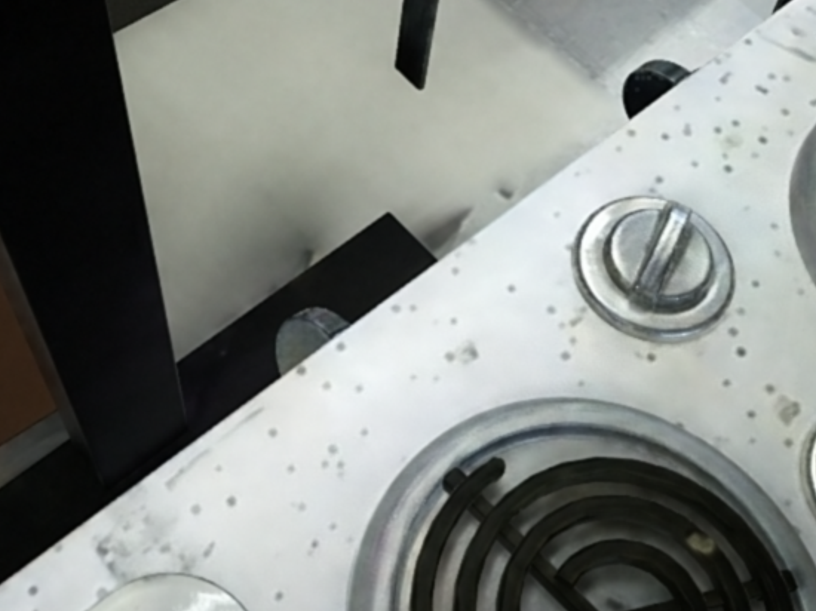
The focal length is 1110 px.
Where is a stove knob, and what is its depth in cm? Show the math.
Location: (659, 272)
Opposite edges: (635, 210), (680, 305)
Size in pixels = √((680 - 635)² + (305 - 210)²) = 105 px
Actual size ≈ 3.5 cm
Distance from the camera = focal length × actual size / size in pixels = 1110 × 3.5 / 105 = 37.0 cm
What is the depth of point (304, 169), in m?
1.058
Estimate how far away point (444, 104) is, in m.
1.106
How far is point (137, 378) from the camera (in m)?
0.735
